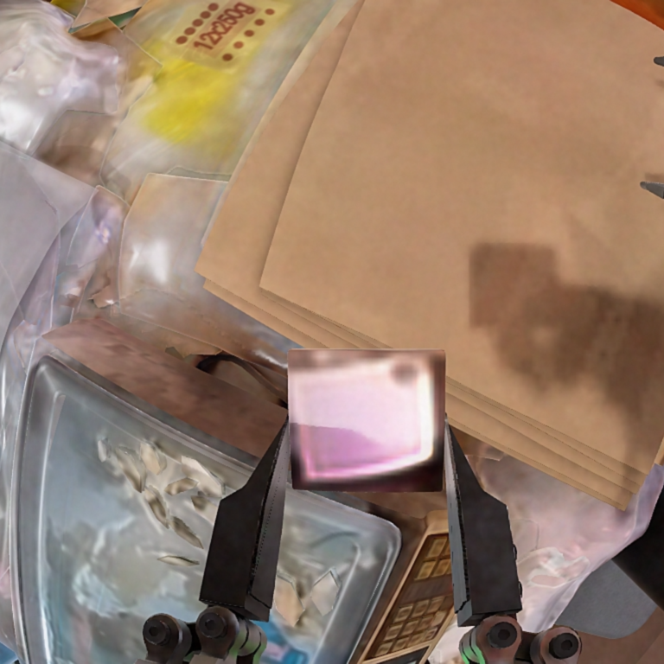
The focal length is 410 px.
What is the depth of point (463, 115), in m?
0.228
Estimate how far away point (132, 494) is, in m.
0.182
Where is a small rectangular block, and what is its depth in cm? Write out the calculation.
Position in the image: (342, 401)
Edges: (288, 420), (445, 420)
Apparent span = 445 − 288 = 157 px
True span ≈ 4.5 cm
Distance from the camera = focal length × true span ÷ apparent span = 410 × 4.5 ÷ 157 = 11.8 cm
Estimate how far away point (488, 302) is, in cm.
22.7
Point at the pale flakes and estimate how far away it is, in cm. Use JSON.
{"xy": [194, 480], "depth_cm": 18.0}
